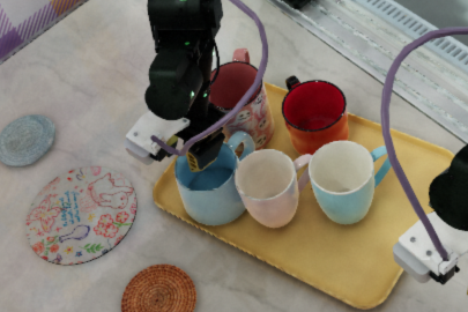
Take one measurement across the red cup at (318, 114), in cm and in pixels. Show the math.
Physical size: about 8.8 cm
Edges: (283, 117), (347, 112)
Size in pixels = sqrt((347 - 283)^2 + (117 - 112)^2) = 64 px
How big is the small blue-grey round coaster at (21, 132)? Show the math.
Physical size: about 10.9 cm
Edges: (2, 162), (47, 117)
Size in pixels = sqrt((47 - 2)^2 + (162 - 117)^2) = 64 px
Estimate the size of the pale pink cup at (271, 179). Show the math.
Physical size: about 10.8 cm
Edges: (265, 225), (275, 150)
Size in pixels = sqrt((275 - 265)^2 + (225 - 150)^2) = 76 px
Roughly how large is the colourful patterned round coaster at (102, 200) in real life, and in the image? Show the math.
Physical size: about 18.3 cm
Edges: (28, 241), (133, 189)
Size in pixels = sqrt((133 - 28)^2 + (241 - 189)^2) = 117 px
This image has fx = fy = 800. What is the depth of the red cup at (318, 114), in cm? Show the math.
Distance = focal length * physical size / size in pixels = 800 * 8.8 / 64 = 110.0 cm
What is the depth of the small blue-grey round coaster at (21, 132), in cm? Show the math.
Distance = focal length * physical size / size in pixels = 800 * 10.9 / 64 = 136.2 cm
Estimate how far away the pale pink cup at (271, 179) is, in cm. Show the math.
Distance = focal length * physical size / size in pixels = 800 * 10.8 / 76 = 113.7 cm
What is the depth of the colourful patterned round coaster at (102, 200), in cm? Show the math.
Distance = focal length * physical size / size in pixels = 800 * 18.3 / 117 = 125.1 cm
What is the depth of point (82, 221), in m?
1.241
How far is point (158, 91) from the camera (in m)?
0.953
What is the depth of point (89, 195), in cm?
126.5
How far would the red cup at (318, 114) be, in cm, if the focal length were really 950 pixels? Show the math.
Distance = focal length * physical size / size in pixels = 950 * 8.8 / 64 = 130.6 cm
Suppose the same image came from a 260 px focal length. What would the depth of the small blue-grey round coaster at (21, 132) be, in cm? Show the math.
Distance = focal length * physical size / size in pixels = 260 * 10.9 / 64 = 44.3 cm
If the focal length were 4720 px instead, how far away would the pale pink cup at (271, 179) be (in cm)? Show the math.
Distance = focal length * physical size / size in pixels = 4720 * 10.8 / 76 = 670.7 cm
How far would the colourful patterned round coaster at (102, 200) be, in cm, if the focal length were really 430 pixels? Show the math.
Distance = focal length * physical size / size in pixels = 430 * 18.3 / 117 = 67.3 cm
